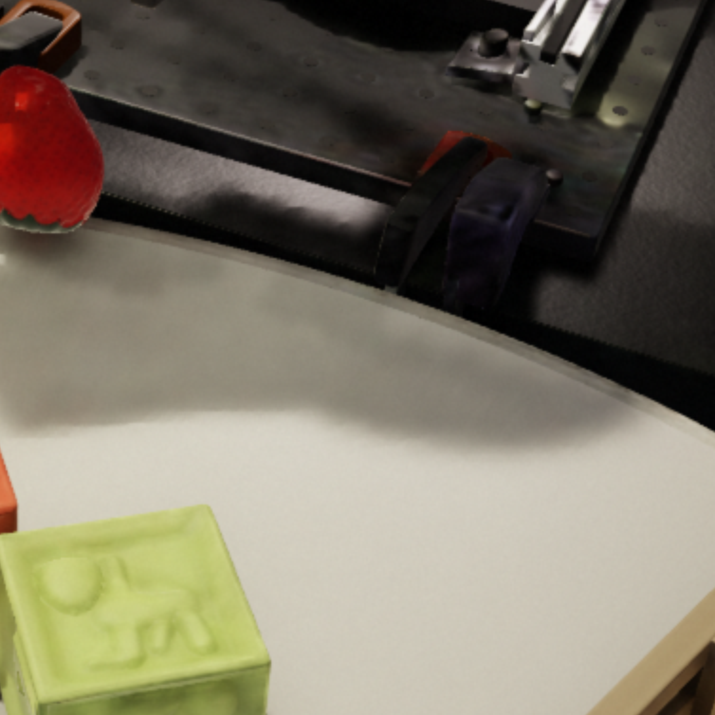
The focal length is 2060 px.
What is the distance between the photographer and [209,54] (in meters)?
0.856

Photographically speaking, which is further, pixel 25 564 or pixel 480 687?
pixel 480 687

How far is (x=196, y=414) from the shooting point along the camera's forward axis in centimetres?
60.2

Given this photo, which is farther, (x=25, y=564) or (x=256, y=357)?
(x=256, y=357)

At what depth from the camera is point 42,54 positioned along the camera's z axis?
2.677 ft

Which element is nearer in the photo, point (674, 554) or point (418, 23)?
point (674, 554)

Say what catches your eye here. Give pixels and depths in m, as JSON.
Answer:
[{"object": "red strawberry", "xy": [35, 122], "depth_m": 0.630}, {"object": "yellow green cube", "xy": [124, 700], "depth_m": 0.459}]

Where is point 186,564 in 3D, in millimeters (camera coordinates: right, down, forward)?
(-41, 49, 488)

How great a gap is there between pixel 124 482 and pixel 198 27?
0.340 m

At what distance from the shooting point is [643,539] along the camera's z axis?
57.9cm

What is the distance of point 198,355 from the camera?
622 mm

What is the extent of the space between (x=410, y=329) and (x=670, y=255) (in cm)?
19.5

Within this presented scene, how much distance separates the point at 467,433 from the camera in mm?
606

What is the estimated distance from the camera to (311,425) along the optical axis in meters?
0.603

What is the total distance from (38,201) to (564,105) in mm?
283

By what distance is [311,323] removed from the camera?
2.095 feet

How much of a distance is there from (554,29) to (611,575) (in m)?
0.339

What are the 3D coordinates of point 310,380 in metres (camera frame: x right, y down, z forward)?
(-0.014, 0.007, 0.618)
